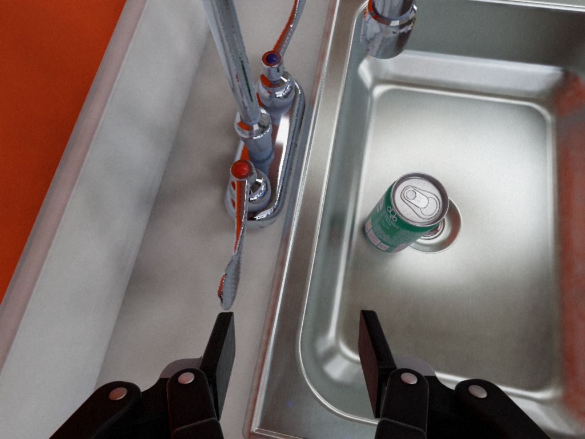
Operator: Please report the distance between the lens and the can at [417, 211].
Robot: 33.3 centimetres
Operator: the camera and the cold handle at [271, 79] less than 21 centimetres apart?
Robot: no
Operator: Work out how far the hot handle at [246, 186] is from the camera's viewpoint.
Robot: 27.0 centimetres
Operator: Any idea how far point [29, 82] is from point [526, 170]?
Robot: 49.5 centimetres
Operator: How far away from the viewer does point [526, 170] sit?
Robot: 44.2 centimetres
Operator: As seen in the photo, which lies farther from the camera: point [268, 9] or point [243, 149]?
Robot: point [268, 9]
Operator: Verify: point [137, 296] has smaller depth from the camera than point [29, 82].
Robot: no
